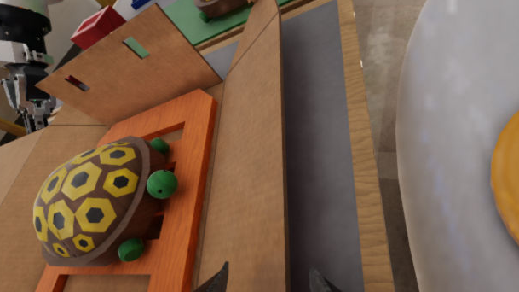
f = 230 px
How much further along its pointing direction must the tool tip go to reach the level of the tortoise seen at (128, 190)?
A) 20 cm
B) 7 cm
C) 4 cm
D) 11 cm
Answer:
B
From the camera, how far is the point at (160, 266)?
A) 7 cm
B) 15 cm
Answer:
B
How long is a straight line from the fingertips to the point at (256, 285)? Give it in centimeters.
Answer:
1 cm
Must the end effector translate rightward to align with the tortoise seen at (128, 190)?
A) Yes
B) No
Answer:
B
